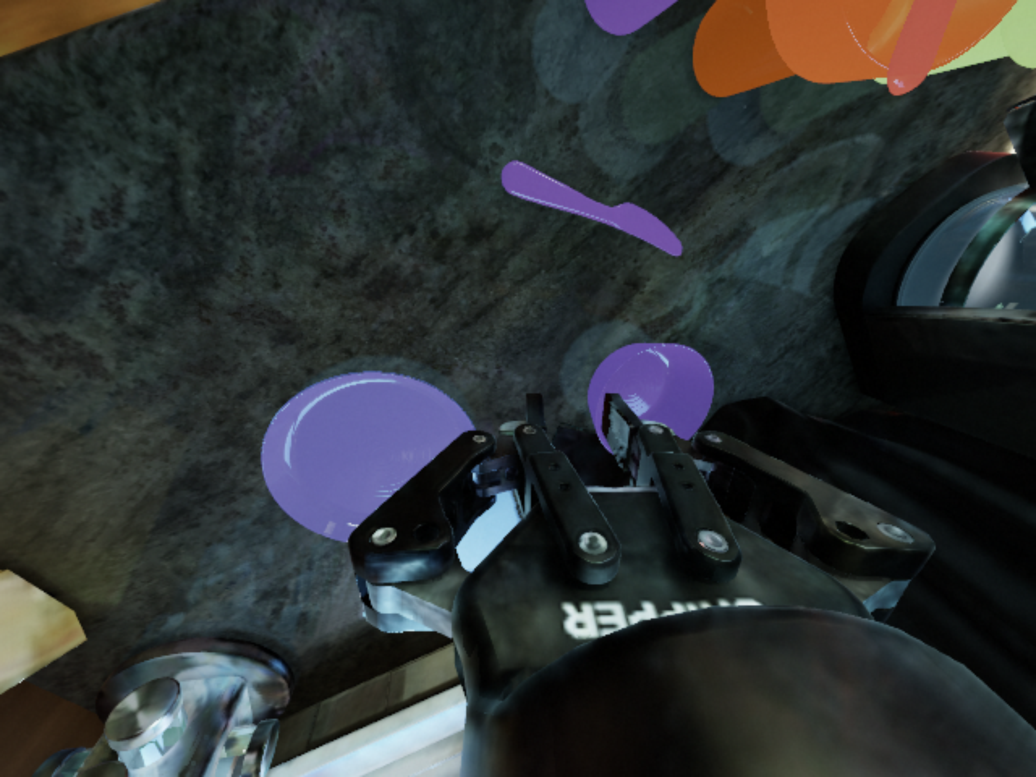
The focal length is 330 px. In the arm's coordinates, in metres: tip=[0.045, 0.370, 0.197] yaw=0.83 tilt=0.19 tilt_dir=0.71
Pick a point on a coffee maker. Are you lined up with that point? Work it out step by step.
Coffee maker: pixel (985, 365)
Where the gripper would land: (513, 337)
Gap right in the image ~ 0.383 m
Gap up in the image ~ -0.013 m
Image right, in the arm's axes = (cos(yaw), sin(yaw)) = (cos(0.83), sin(0.83)) = (0.675, 0.738)
Image up, in the arm's axes = (-sin(yaw), cos(yaw)) = (-0.738, 0.675)
Move = gap right * image right + gap up * image up = 0.383 * (0.675, 0.738) + (-0.013) * (-0.738, 0.675) = (0.268, 0.274) m
Goal = tip + move = (0.045, 0.370) + (0.268, 0.274) = (0.313, 0.644) m
Length of the move = sqrt(0.268**2 + 0.274**2) = 0.383 m
Lined up (within 0.02 m)? 0.383 >= 0.02, so no
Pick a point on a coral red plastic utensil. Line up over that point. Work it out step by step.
Coral red plastic utensil: pixel (926, 16)
Where the gripper would land: (513, 337)
Gap right in the image ~ 0.153 m
Gap up in the image ~ 0.168 m
Image right, in the arm's axes = (cos(yaw), sin(yaw)) = (cos(0.83), sin(0.83)) = (0.675, 0.738)
Image up, in the arm's axes = (-sin(yaw), cos(yaw)) = (-0.738, 0.675)
Move = gap right * image right + gap up * image up = 0.153 * (0.675, 0.738) + 0.168 * (-0.738, 0.675) = (-0.021, 0.226) m
Goal = tip + move = (0.045, 0.370) + (-0.021, 0.226) = (0.024, 0.596) m
Length of the move = sqrt((-0.021)**2 + 0.226**2) = 0.227 m
Lined up before moving (within 0.02 m)? 0.227 >= 0.02, so no
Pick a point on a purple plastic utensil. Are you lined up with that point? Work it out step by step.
Purple plastic utensil: pixel (547, 188)
Where the gripper would land: (513, 337)
Gap right in the image ~ 0.026 m
Gap up in the image ~ 0.118 m
Image right, in the arm's axes = (cos(yaw), sin(yaw)) = (cos(0.83), sin(0.83)) = (0.675, 0.738)
Image up, in the arm's axes = (-sin(yaw), cos(yaw)) = (-0.738, 0.675)
Move = gap right * image right + gap up * image up = 0.026 * (0.675, 0.738) + 0.118 * (-0.738, 0.675) = (-0.070, 0.099) m
Goal = tip + move = (0.045, 0.370) + (-0.070, 0.099) = (-0.025, 0.469) m
Length of the move = sqrt((-0.070)**2 + 0.099**2) = 0.121 m
Lined up (within 0.02 m)? 0.121 >= 0.02, so no
